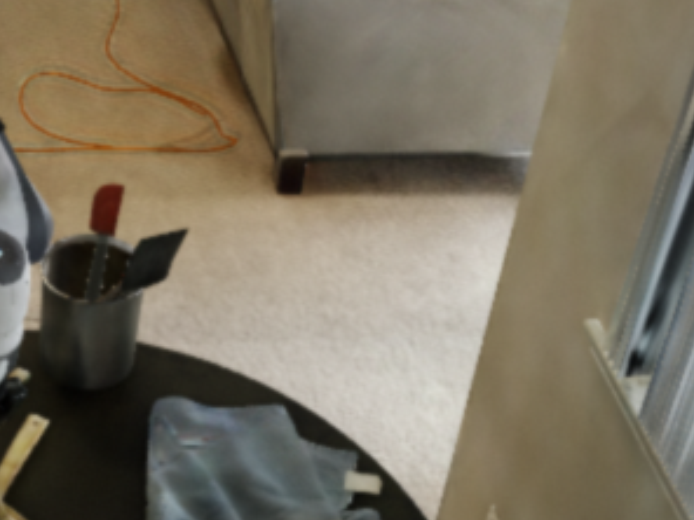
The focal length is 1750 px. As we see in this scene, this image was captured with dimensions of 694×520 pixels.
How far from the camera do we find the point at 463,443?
2972 millimetres

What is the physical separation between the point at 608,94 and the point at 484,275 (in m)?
1.586

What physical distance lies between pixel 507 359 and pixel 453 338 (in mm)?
982

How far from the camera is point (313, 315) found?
12.257 ft

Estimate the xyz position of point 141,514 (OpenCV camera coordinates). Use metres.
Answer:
(-0.255, 0.316, 2.167)

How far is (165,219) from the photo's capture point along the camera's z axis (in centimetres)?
392.6

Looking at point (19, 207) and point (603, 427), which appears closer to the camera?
point (19, 207)

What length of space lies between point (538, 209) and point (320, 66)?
1.352 meters

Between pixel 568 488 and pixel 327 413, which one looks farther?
pixel 327 413

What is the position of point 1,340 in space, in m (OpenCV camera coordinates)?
(-0.391, 0.092, 1.970)

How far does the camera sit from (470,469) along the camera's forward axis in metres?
2.942

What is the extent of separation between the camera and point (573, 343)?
2.515m

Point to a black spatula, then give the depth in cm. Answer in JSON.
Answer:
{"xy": [148, 258], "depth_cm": 217.0}

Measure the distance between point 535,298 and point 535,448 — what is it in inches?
8.99

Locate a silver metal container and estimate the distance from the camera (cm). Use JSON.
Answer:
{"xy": [87, 359], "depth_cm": 229.3}

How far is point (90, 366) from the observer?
2.302 m

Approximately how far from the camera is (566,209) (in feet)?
8.288

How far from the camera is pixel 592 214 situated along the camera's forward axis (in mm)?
2441

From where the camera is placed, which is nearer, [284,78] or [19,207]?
[19,207]
